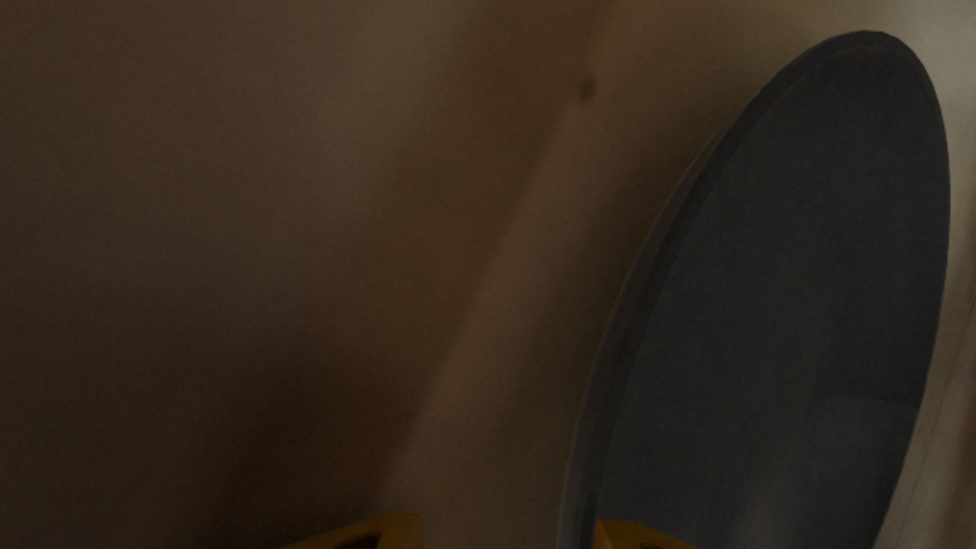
The spot at (897, 444) sits on which side of the fingers, left or right? right
Is the gripper going to be short of the spot at (672, 398) even after moving 20 mm in the direction it points? Yes or no? yes
which way to nudge the arm for the spot at (672, 398), left or right right
Does the spot at (660, 357) lie on the left-hand or right-hand side of the gripper? right
Along the approach vector, what's the offset from the TCP to the spot at (897, 444)? In mm, please. approximately 106 mm
